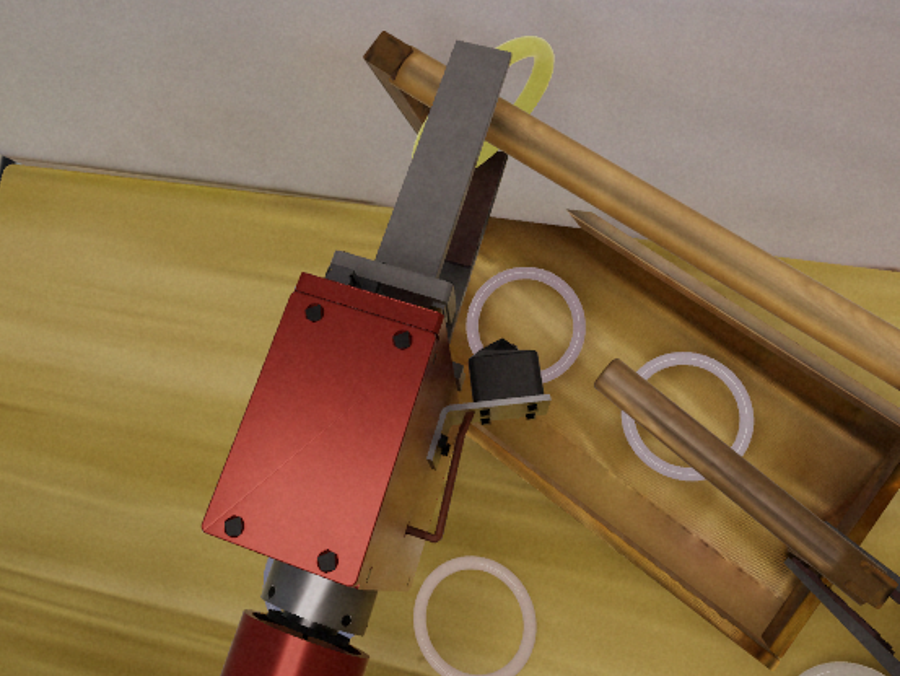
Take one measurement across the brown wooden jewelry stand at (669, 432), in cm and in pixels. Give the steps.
Real span: about 14.8 cm
Opposite edges: (593, 532), (758, 318)
Apparent span = sqrt((758 - 593)^2 + (532 - 318)^2) = 270 px
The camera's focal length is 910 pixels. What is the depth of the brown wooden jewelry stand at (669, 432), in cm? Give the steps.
Depth = focal length * real span / apparent span = 910 * 14.8 / 270 = 49.9 cm
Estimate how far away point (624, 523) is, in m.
0.525
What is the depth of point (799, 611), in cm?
46.7
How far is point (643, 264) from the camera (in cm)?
54.0
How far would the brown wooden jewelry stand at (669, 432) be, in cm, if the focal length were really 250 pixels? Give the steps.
Depth = focal length * real span / apparent span = 250 * 14.8 / 270 = 13.7 cm
